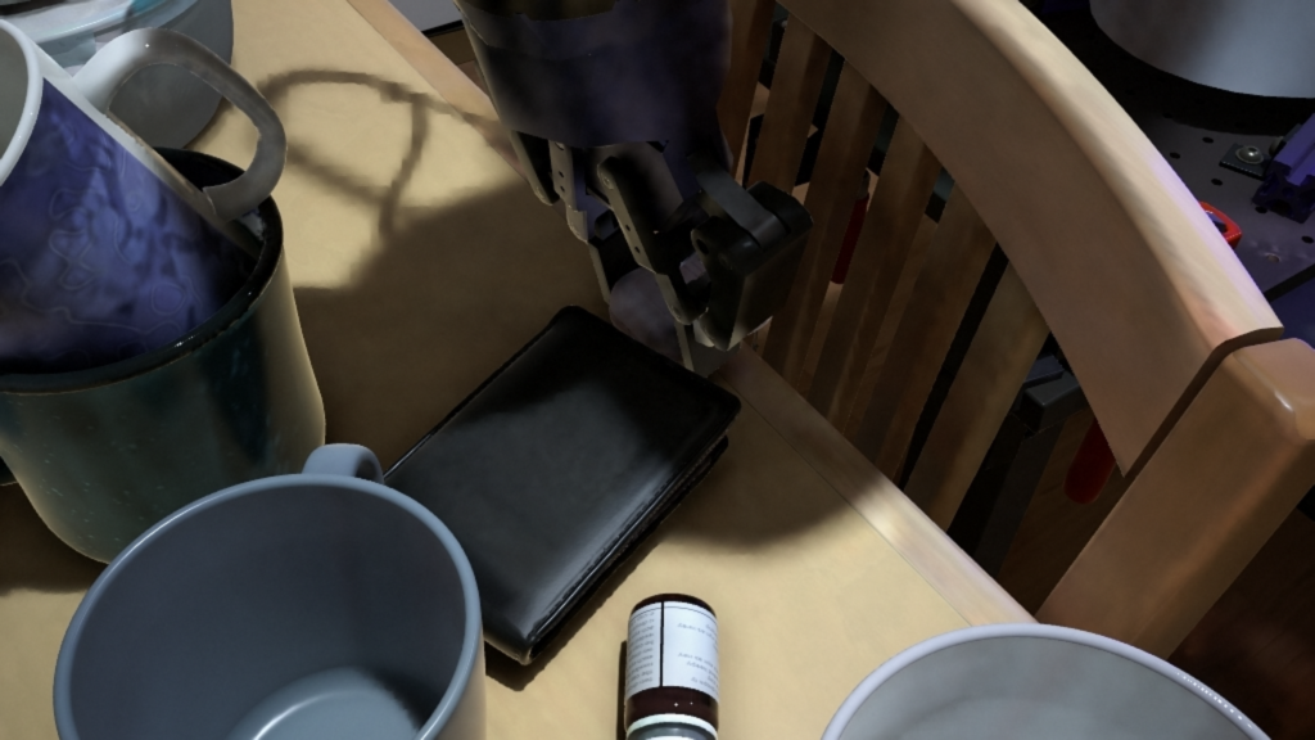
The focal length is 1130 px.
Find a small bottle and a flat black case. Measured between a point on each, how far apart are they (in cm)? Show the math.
Small bottle: pixel (660, 626), depth ≈ 31.6 cm
Flat black case: pixel (596, 468), depth ≈ 34.8 cm
Difference across the image ≈ 4.6 cm
Depth difference = 34.8 - 31.6 = 3.2 cm
Total distance = √(difference across the image² + depth difference²) = √(4.6² + 3.2²) = 5.6 cm
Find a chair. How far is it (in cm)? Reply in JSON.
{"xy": [1155, 321], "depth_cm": 31.8}
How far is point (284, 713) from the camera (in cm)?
31.7
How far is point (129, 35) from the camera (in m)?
0.287
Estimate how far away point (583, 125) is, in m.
0.301
